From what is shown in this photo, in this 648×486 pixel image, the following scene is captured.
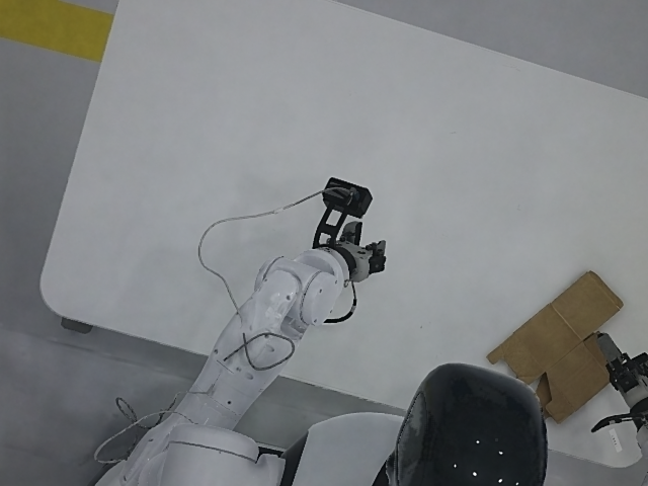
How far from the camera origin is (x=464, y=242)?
3030mm

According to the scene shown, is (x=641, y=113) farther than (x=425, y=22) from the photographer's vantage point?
No

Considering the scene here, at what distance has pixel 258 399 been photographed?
3665mm

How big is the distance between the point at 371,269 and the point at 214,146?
0.347 m

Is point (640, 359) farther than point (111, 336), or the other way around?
point (111, 336)

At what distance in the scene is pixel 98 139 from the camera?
2.925m

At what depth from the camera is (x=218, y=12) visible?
298.6 cm

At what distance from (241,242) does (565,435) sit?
603 mm

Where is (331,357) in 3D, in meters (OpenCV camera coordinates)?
(0.012, 0.179, 2.965)

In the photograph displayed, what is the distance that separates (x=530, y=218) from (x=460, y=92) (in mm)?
231

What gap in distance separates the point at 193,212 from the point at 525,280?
54.5cm

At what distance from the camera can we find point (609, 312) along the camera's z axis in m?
3.041

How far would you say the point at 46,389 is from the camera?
3.581 m

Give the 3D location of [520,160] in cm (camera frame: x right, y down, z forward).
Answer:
(31.7, -13.3, 306.5)

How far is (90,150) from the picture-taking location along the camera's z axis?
2920 mm

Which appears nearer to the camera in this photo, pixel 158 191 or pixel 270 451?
pixel 158 191

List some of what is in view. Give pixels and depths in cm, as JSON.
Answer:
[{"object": "brown flattened carton", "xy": [576, 370], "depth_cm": 302.8}]

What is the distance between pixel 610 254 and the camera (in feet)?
10.105
